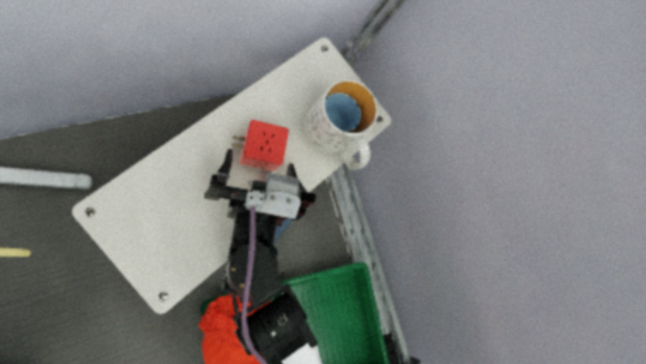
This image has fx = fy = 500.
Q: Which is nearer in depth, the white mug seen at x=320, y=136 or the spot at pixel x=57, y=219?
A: That's the white mug seen at x=320, y=136.
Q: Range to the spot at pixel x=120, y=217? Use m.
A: 0.748 m or so.
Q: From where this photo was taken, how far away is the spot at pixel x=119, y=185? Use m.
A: Maybe 0.755 m.
